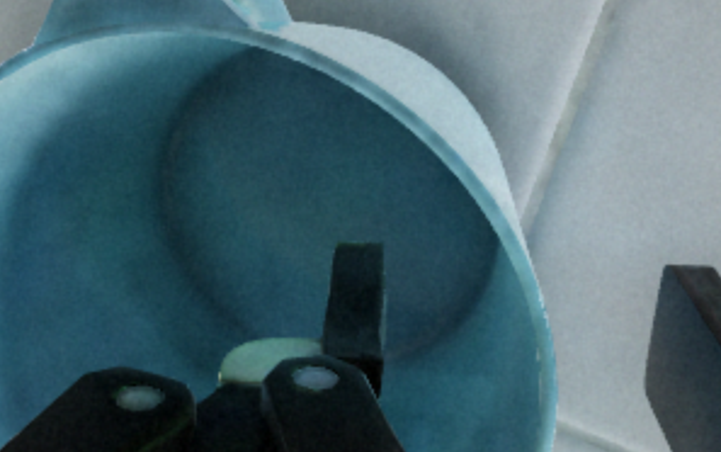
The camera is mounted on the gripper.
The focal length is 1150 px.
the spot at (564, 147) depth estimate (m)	0.20
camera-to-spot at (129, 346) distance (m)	0.21
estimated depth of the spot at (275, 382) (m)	0.12
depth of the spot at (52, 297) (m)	0.20
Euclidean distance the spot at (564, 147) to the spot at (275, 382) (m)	0.10
